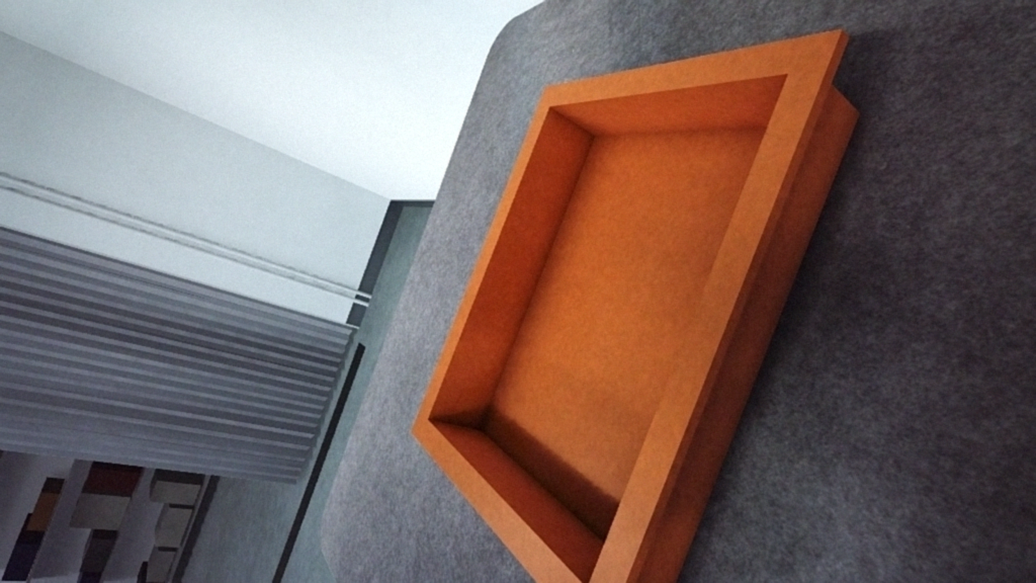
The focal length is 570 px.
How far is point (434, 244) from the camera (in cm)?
77.4
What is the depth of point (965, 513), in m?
0.241
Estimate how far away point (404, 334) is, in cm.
76.2
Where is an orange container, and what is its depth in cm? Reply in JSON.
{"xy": [591, 317], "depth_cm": 46.4}
